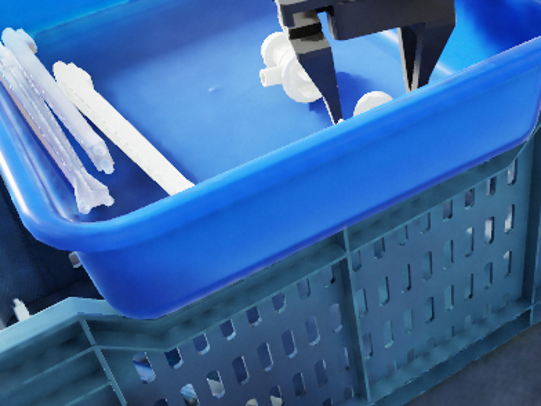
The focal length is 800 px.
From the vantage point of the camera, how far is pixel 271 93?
0.585m

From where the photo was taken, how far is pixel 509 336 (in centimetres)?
67.3

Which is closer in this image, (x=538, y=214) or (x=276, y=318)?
(x=276, y=318)

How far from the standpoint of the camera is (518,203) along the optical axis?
1.935 feet

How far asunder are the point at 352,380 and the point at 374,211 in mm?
206

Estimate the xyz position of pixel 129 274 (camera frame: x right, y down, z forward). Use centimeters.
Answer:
(-6.8, 3.4, 38.9)

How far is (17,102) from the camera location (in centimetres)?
60.7

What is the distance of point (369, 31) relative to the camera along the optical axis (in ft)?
1.469

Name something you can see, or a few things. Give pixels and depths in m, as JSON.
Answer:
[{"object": "white plastic rod", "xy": [100, 112], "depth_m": 0.566}, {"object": "translucent plastic rod", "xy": [4, 61], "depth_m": 0.631}, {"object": "translucent white rod", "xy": [35, 72], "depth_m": 0.626}]

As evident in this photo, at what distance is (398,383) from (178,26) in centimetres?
35.0

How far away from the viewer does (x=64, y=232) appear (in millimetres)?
360

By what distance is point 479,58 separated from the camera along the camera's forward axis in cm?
53.0

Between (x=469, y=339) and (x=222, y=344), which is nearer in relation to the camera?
(x=222, y=344)

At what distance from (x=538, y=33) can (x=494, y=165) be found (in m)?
0.102

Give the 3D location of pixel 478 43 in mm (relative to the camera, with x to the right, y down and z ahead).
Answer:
(138, -106, 526)

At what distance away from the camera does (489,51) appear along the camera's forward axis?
51.8cm

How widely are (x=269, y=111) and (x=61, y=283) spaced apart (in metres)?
0.347

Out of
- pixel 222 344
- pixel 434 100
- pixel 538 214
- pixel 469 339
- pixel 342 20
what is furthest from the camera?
pixel 469 339
